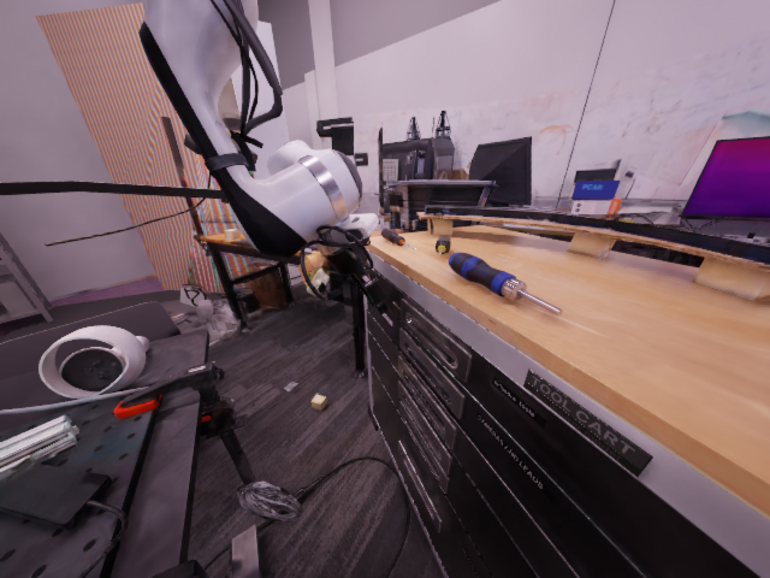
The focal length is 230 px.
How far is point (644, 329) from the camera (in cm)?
24.7
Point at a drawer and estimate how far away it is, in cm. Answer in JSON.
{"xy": [551, 512], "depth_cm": 24.8}
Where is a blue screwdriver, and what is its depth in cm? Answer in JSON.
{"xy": [475, 272], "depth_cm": 34.0}
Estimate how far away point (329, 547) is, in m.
0.72
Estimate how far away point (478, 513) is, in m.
0.37
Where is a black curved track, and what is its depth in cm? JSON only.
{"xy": [728, 259], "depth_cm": 29.7}
